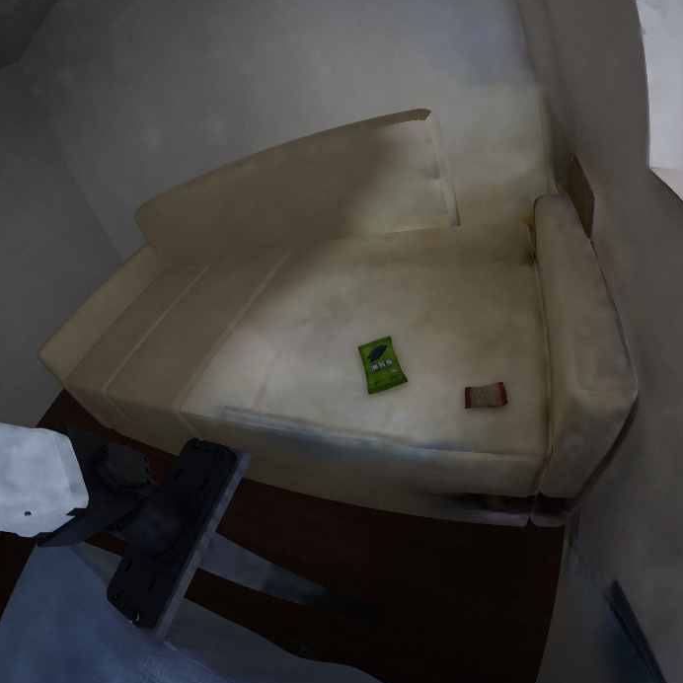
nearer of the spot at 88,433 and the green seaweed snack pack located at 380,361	the spot at 88,433
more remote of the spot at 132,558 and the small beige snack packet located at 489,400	the small beige snack packet located at 489,400
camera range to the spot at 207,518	28.4 centimeters
